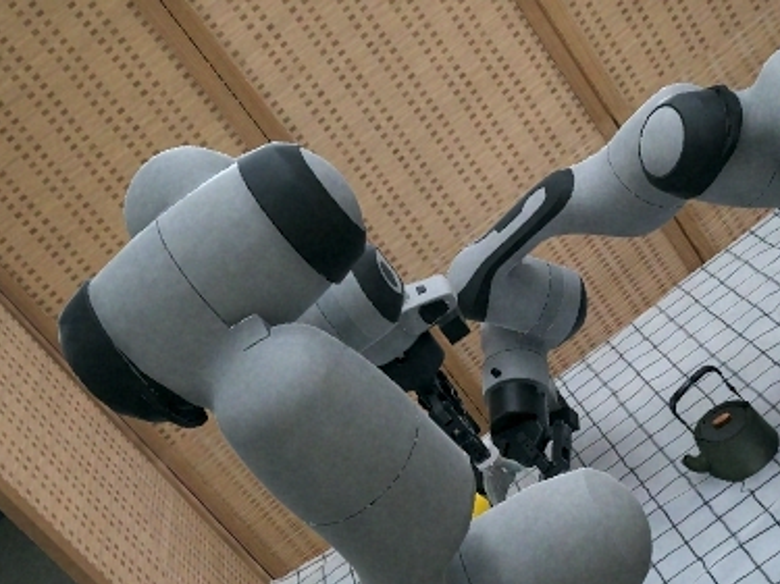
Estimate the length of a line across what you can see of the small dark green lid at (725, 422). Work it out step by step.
Actual span ≈ 5.9 cm
Edges: (703, 437), (744, 410)
Apparent span = √((744 - 703)² + (437 - 410)²) = 49 px
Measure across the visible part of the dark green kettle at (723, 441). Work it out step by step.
Actual span ≈ 13.7 cm
Edges: (676, 391), (754, 473)
Apparent span = √((754 - 676)² + (473 - 391)²) = 113 px
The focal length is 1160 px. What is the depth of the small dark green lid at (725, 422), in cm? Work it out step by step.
Depth = focal length · actual span / apparent span = 1160 · 5.9 / 49 = 139.7 cm
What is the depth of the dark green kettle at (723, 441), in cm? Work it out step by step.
Depth = focal length · actual span / apparent span = 1160 · 13.7 / 113 = 140.6 cm
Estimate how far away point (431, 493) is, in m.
0.767
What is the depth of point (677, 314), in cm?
177.6
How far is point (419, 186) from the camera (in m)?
1.976
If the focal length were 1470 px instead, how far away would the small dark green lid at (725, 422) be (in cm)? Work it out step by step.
Depth = focal length · actual span / apparent span = 1470 · 5.9 / 49 = 177.0 cm
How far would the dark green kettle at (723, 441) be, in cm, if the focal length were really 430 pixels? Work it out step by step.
Depth = focal length · actual span / apparent span = 430 · 13.7 / 113 = 52.1 cm
